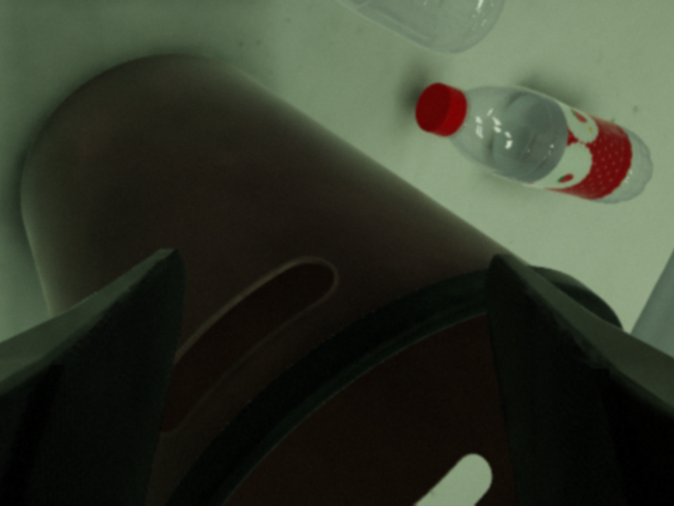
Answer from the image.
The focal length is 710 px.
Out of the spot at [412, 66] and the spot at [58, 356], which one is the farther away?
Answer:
the spot at [412, 66]
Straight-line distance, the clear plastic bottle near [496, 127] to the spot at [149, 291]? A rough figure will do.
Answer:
37 cm
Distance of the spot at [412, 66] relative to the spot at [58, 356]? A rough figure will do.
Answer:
41 cm
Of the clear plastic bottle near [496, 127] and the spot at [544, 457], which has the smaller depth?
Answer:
the spot at [544, 457]
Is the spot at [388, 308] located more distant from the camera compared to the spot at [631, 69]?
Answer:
no
